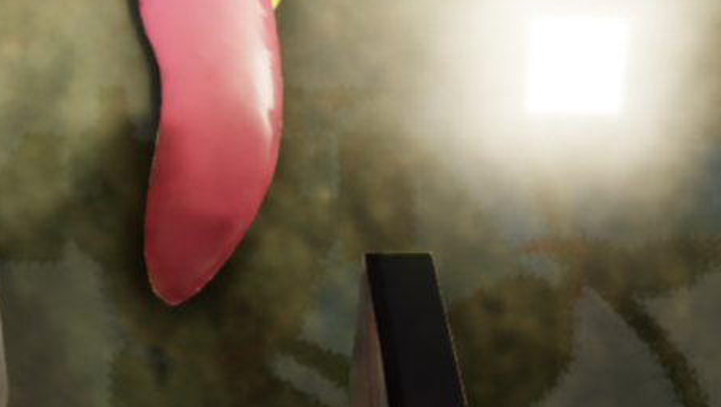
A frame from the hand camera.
How far away does the point at (277,239) sit from the point where this was shot? Tell me briefly.
I'd say 21.2 cm.
How far away does the pink utensil at pixel (212,86) sit from the point where this was shot? Tell me briefly.
I'd say 19.6 cm.
How far away does the point at (8,34) sit from the point where this was shot? Tell me briefly.
I'd say 20.0 cm.
How far away does the point at (343,390) sit from the point where this was shot? Tell me briefly.
I'd say 21.9 cm.
How far away does the point at (61,3) sit from the point where this was shot? Tell me briefly.
I'd say 20.0 cm.
How far away does the point at (54,61) sit from the point where this was shot? Tell me briefly.
I'd say 20.2 cm.
At what distance from the camera does the point at (204,16) appear? Tell me briefly.
19.4 cm or so.
